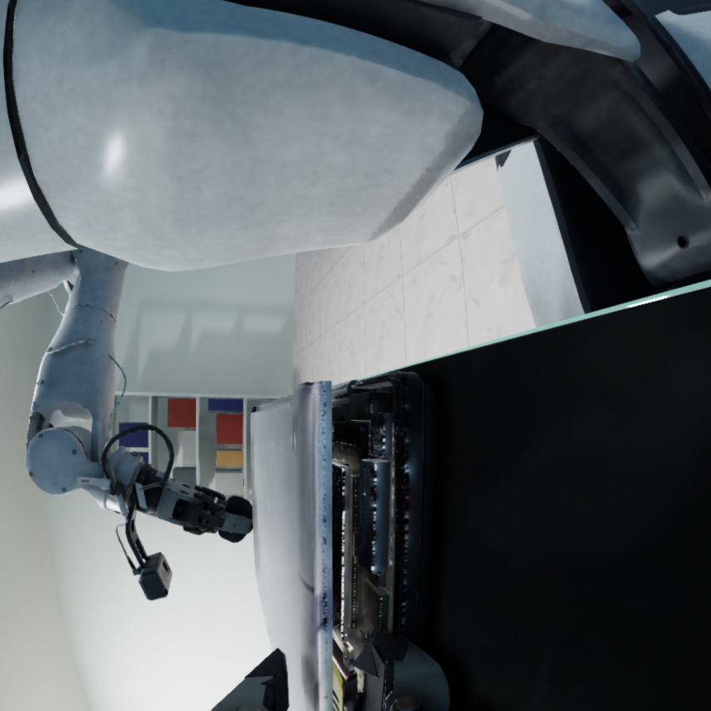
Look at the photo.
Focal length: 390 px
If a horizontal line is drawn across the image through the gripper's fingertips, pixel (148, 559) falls above it.
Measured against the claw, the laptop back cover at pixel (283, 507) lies left.
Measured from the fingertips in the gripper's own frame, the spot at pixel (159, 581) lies 19.4 cm left, 8.4 cm down and 25.0 cm forward.
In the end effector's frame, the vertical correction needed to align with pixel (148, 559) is 7.1 cm down.
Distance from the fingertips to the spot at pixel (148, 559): 36.8 cm.
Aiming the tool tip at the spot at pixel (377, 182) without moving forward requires 2.5 cm right and 21.1 cm up.
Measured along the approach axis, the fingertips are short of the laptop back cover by 3.0 cm.
